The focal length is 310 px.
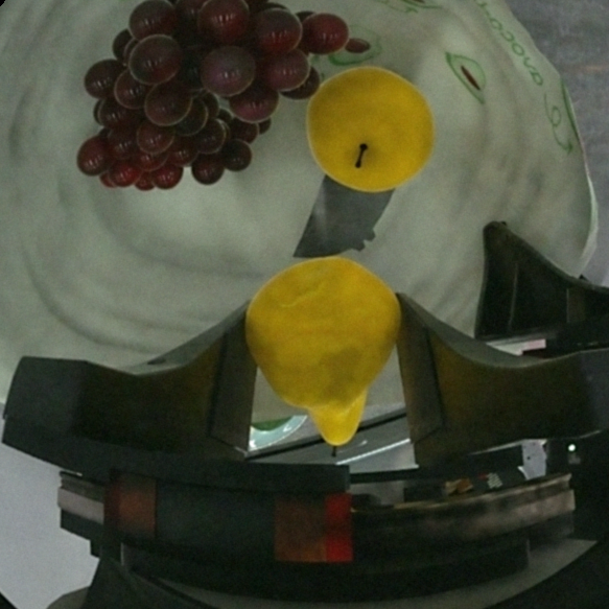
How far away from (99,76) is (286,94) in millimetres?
80

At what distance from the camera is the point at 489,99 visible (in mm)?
136

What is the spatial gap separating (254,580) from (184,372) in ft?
0.189

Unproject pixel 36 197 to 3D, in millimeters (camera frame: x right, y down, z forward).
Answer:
(-144, -57, 118)

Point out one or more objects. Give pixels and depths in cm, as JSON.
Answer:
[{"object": "yellow round fruit", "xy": [397, 138], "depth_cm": 13.8}, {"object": "yellow pear", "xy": [314, 323], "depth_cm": 10.6}, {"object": "dark red grapes", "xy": [254, 55], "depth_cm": 9.0}]

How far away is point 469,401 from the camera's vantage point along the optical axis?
0.224 ft

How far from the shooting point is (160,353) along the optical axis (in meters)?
0.180

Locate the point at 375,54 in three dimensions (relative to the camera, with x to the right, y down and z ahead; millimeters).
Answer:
(43, -172, 165)

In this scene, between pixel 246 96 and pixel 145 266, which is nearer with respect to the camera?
pixel 246 96

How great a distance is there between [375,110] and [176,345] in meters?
0.176

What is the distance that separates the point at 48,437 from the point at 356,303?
9.5 centimetres

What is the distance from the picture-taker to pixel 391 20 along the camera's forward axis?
11.5cm

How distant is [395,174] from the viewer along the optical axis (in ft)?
0.508

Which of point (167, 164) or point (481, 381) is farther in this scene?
point (167, 164)

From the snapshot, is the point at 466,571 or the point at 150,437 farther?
the point at 150,437

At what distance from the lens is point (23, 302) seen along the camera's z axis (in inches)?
4.45

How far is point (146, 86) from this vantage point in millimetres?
90

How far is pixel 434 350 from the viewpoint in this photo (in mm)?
95
